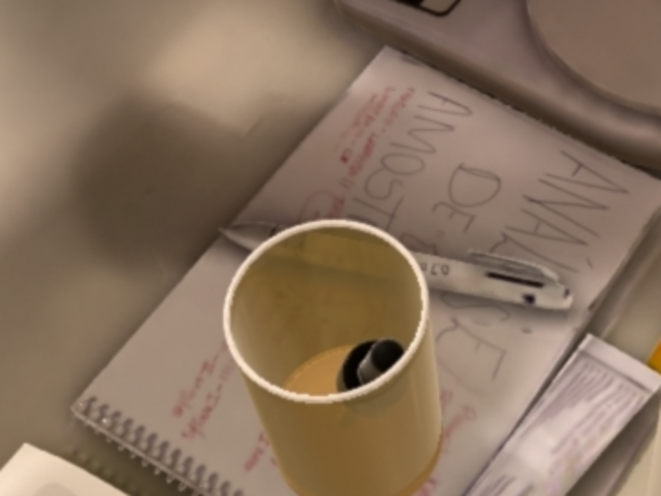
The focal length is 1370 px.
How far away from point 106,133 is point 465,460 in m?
0.236

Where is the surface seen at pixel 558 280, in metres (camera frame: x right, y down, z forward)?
(0.093, 0.013, 0.558)

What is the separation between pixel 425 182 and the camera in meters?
0.592

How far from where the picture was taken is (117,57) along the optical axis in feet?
2.180

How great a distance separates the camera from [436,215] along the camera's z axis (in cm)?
58.2

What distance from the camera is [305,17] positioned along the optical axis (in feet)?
2.177

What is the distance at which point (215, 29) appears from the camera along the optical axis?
666mm

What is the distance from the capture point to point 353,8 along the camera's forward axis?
0.642 meters

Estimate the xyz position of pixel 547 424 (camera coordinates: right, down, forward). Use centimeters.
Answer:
(8.2, 6.6, 52.1)

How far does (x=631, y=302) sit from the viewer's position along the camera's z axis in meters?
0.560

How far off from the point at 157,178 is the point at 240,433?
0.454ft

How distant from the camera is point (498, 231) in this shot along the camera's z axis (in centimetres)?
57.4
